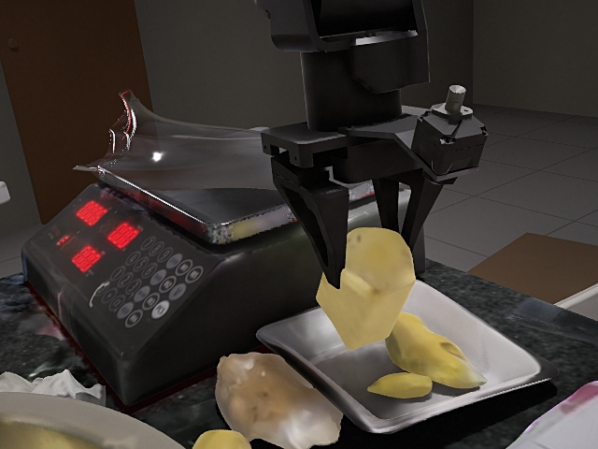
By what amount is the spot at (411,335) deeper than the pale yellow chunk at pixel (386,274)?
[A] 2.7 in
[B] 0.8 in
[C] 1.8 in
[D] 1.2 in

A

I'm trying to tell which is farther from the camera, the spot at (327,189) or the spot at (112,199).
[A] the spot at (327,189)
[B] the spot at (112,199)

B

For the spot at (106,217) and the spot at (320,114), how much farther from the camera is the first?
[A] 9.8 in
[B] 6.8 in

A

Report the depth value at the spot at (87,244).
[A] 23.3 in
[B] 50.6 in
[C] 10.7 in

A

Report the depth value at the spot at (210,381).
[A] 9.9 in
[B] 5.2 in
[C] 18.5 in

C

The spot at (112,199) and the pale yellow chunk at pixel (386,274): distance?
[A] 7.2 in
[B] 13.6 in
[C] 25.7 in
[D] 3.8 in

B

